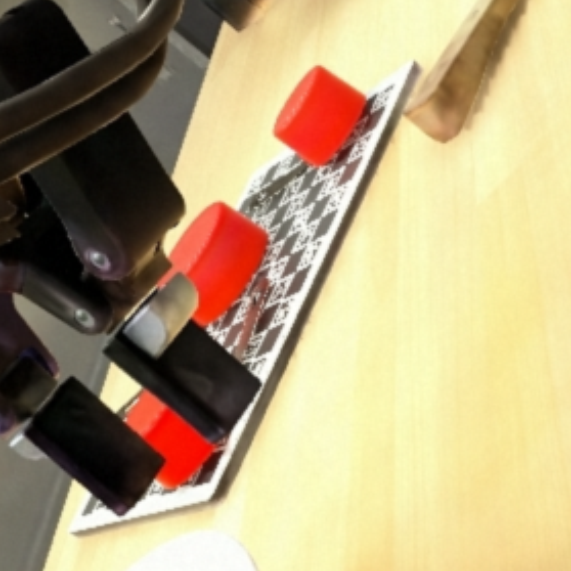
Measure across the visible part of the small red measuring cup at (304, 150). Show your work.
Real size ≈ 3.8 cm
Opposite edges: (272, 129), (325, 164)
Size in pixels = √((325 - 272)² + (164 - 129)²) = 64 px
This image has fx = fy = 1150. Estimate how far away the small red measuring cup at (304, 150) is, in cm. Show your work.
Distance from the camera = focal length × real size / size in pixels = 1150 × 3.8 / 64 = 68.3 cm
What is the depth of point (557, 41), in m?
0.54
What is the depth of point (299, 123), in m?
0.68
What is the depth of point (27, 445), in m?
0.32
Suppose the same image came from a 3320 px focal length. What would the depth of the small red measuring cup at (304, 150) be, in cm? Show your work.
Distance from the camera = focal length × real size / size in pixels = 3320 × 3.8 / 64 = 197.1 cm
